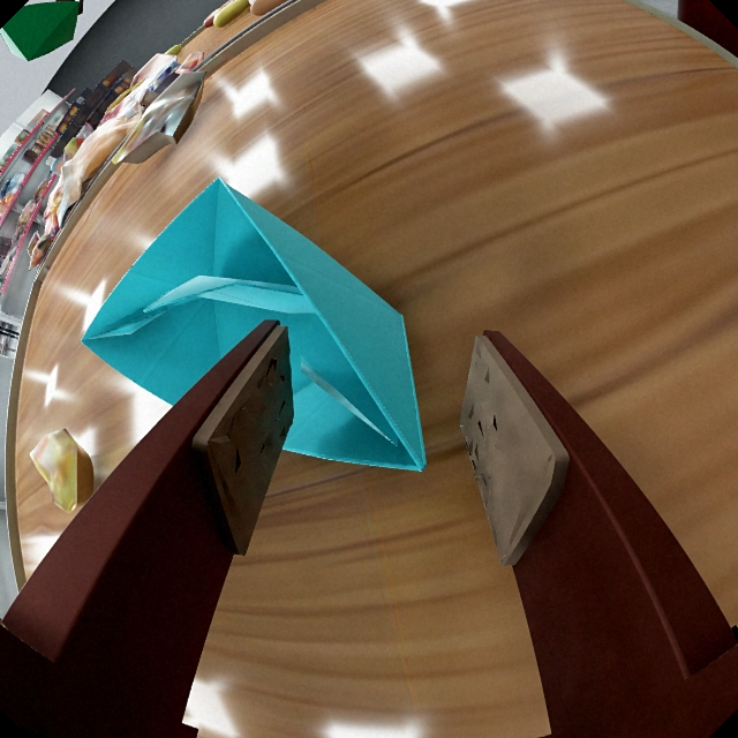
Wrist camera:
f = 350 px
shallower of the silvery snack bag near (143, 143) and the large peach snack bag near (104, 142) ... silvery snack bag
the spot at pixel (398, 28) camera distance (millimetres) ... 186
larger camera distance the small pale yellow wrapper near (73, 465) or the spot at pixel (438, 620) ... small pale yellow wrapper near (73, 465)
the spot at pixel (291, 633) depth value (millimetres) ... 110
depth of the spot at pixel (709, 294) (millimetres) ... 74
